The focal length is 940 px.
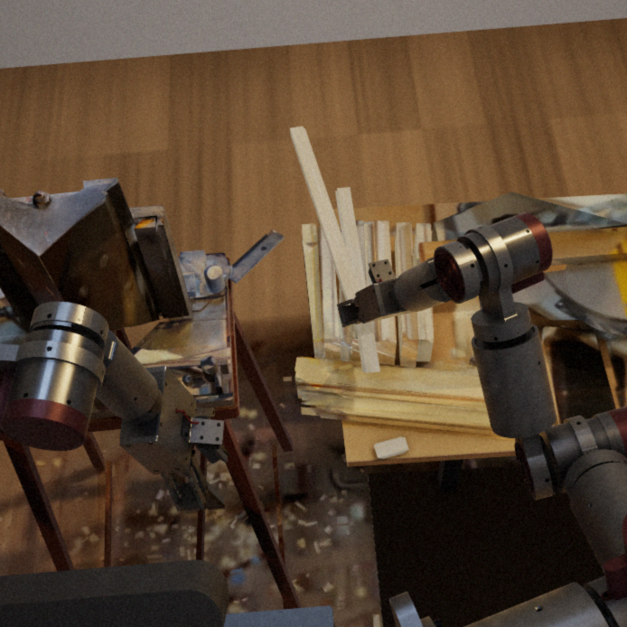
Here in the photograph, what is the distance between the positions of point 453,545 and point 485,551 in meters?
0.071

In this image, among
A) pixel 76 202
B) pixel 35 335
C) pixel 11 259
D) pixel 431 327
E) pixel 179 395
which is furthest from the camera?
pixel 431 327

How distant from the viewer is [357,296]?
116.9 cm

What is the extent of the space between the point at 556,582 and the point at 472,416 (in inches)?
33.52

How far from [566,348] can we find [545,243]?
523 mm

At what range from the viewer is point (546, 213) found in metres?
1.522

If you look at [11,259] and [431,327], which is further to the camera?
[431,327]

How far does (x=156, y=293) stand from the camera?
129.3 centimetres

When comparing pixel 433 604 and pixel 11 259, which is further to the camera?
pixel 433 604

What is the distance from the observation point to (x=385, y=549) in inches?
82.69

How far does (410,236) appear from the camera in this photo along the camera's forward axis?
4.894ft

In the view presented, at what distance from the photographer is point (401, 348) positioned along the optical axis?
1411 millimetres

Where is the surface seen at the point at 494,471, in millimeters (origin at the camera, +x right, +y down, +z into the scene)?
(424, 369, 2184)

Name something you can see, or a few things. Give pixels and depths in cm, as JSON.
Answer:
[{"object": "small light wood offcut", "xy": [387, 450], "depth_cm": 136.9}, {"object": "long light wood strip", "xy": [352, 288], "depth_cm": 131.9}]

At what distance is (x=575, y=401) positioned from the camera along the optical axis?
1.391 metres

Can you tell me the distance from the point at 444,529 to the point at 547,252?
4.219 feet

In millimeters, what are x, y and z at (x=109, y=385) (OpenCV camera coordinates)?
(-179, 63, 826)

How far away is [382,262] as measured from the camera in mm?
1187
